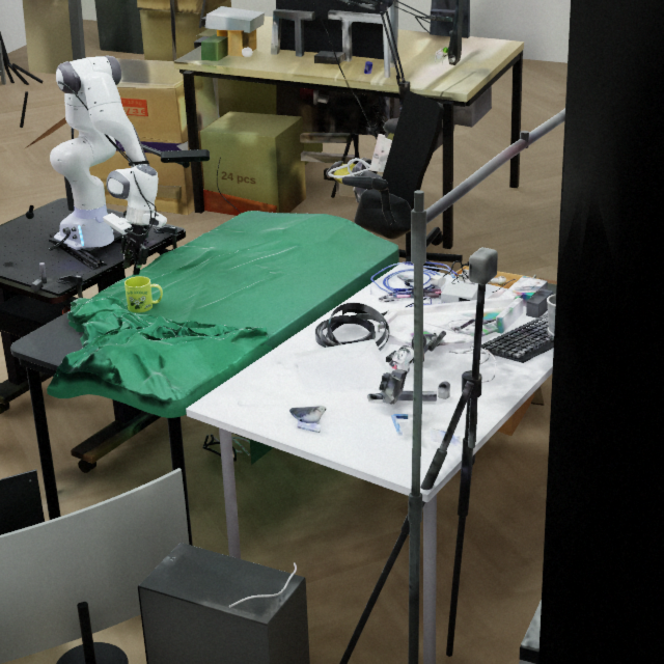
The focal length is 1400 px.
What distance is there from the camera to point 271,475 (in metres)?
5.08

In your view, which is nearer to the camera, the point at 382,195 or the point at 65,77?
the point at 65,77

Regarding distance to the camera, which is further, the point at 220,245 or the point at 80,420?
the point at 80,420

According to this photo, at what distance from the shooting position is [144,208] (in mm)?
4521

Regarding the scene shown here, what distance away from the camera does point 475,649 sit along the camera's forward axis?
4.21 metres

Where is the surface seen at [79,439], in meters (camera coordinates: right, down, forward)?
(-0.966, 0.411, 5.349)

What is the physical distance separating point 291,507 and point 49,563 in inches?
44.25

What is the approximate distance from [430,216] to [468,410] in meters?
0.66

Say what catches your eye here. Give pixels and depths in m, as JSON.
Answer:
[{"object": "yellow mug", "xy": [142, 284], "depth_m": 4.674}, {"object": "black coiled strip", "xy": [362, 314], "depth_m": 4.538}, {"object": "black computer keyboard", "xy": [507, 349], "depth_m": 4.329}]

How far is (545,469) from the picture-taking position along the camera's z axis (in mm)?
5062

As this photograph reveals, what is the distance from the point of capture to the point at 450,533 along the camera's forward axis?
473.2 centimetres

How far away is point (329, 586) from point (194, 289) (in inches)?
43.44

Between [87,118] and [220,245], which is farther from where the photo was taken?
[220,245]

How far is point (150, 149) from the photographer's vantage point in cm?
512.6

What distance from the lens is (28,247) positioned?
506.9 cm

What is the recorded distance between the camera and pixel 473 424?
145.37 inches

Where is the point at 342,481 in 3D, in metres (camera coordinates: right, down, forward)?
(0.039, 0.539, 5.032)

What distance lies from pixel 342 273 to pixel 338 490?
2.554 ft
